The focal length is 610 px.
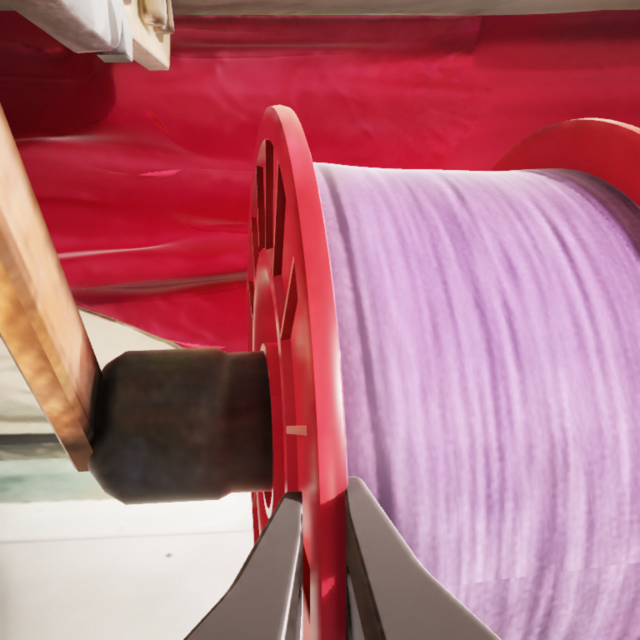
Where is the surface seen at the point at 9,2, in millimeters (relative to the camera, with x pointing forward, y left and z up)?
(234, 120, 122)

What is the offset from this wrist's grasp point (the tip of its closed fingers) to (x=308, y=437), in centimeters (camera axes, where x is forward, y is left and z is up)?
(-0.5, 0.2, 1.4)

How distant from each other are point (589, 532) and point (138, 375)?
4.82 inches

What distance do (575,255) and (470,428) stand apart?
0.173 feet

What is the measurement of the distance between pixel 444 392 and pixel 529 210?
6.0 centimetres

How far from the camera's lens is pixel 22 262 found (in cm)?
11.8

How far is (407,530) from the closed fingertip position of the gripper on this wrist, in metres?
0.02

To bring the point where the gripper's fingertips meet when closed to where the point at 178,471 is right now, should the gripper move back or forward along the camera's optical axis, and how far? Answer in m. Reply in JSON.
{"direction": "forward", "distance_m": 0.061}

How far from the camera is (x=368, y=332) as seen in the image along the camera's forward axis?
0.404 ft

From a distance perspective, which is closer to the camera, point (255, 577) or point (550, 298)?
point (255, 577)

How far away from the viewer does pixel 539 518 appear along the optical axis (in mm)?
123

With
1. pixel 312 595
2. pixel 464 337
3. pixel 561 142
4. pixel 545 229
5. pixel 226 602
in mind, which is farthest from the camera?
pixel 561 142

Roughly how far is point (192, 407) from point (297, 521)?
85mm

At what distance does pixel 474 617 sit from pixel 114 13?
339 mm

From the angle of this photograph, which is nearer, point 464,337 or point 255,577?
point 255,577

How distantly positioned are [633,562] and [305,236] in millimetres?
99

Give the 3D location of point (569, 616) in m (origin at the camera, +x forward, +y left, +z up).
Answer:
(0.131, -0.054, -0.064)

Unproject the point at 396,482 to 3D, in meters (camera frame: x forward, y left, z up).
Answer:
(0.117, -0.015, -0.031)

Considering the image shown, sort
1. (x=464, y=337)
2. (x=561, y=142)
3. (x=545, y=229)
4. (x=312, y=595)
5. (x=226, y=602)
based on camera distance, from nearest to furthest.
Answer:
(x=226, y=602) → (x=312, y=595) → (x=464, y=337) → (x=545, y=229) → (x=561, y=142)

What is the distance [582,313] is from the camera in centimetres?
13.5

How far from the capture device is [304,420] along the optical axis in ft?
0.42

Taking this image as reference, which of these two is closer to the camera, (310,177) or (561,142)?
(310,177)

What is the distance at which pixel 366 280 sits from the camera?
129mm

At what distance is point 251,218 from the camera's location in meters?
0.24

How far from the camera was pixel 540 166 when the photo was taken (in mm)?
206

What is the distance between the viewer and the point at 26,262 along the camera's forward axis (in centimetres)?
12.0

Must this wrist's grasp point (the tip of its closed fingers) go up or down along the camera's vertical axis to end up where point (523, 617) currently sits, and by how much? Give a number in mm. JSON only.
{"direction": "down", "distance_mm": 28}
